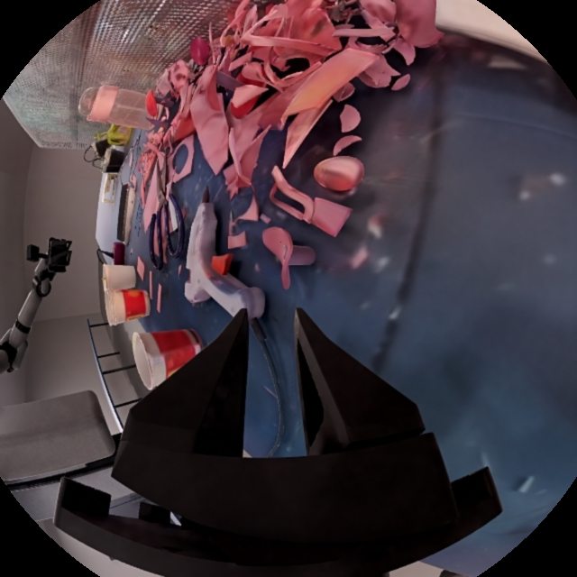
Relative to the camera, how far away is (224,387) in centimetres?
6.2

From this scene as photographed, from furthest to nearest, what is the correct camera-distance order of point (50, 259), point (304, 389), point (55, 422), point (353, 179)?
point (50, 259)
point (55, 422)
point (353, 179)
point (304, 389)

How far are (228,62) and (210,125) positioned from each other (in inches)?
3.30

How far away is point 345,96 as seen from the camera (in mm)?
129

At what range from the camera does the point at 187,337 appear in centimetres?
27.9

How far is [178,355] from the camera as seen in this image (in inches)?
10.14

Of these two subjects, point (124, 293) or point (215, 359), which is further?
point (124, 293)

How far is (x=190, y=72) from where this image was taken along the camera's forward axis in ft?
0.881

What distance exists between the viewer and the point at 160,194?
1.055 ft

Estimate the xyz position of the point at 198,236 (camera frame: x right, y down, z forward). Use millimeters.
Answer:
(-91, -53, 227)

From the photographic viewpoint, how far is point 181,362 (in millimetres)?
261

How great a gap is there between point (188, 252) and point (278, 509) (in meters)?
0.244

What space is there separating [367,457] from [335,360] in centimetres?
3.3

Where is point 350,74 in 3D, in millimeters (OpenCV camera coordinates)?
(36, -126, 96)

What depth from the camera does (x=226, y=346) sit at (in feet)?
0.240

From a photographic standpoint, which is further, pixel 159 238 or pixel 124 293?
pixel 124 293

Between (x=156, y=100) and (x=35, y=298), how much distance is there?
0.706 metres
